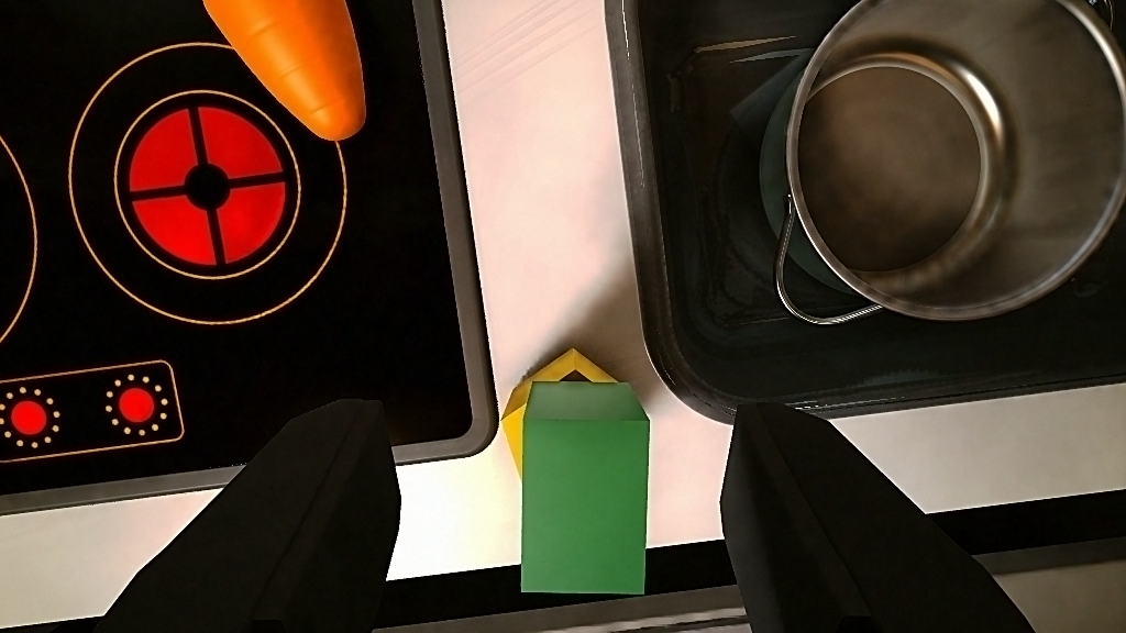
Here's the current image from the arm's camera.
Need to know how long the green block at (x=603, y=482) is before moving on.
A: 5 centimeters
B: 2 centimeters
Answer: A
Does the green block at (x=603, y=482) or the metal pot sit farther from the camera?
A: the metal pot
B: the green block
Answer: A
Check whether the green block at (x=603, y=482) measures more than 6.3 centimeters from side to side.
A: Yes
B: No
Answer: B
